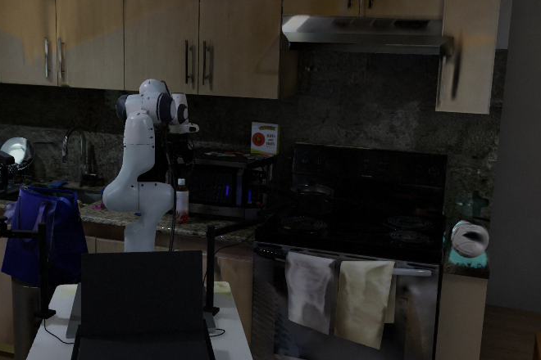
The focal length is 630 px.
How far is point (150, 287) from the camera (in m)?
1.783
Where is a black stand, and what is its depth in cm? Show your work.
Location: (163, 323)
Endpoints: (81, 320), (203, 312)
Span in the image = √((203 - 81)² + (320 - 312)²) = 122 px
Physical span ≈ 34.0 cm
Distance from the camera = focal length × physical span / span in the image = 630 × 34.0 / 122 = 175.6 cm
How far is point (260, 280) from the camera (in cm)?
264.3
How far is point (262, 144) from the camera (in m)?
3.105
